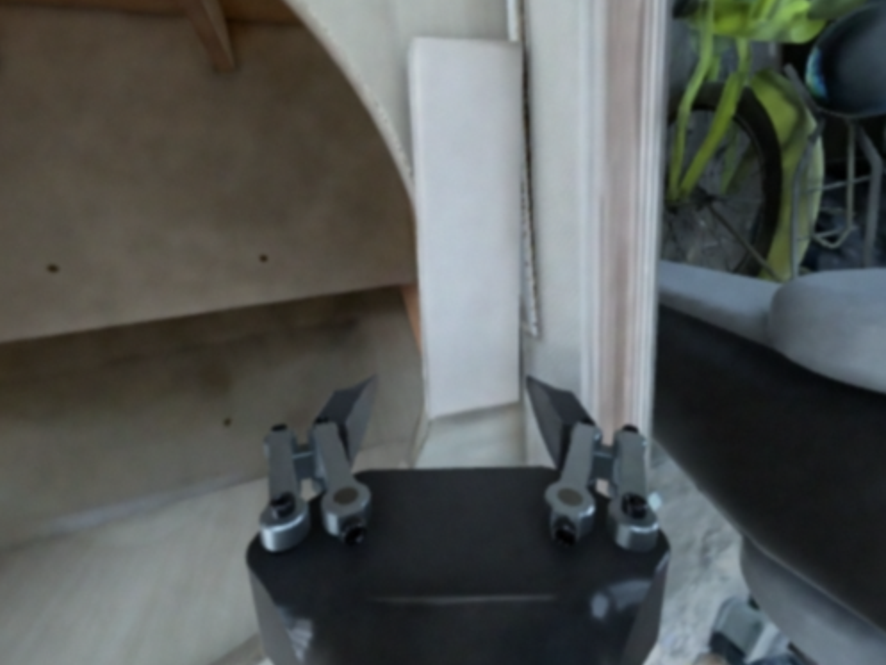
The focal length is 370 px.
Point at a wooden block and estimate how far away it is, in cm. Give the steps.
Position in the image: (478, 341)
Endpoints: (464, 39), (464, 411)
Apparent size = 411 - 39 = 372 px
True size ≈ 17.5 cm
Distance from the camera = focal length × true size / apparent size = 370 × 17.5 / 372 = 17.4 cm
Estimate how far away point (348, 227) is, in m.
0.46
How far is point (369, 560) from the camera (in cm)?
7.7
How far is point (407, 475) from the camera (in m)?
0.10
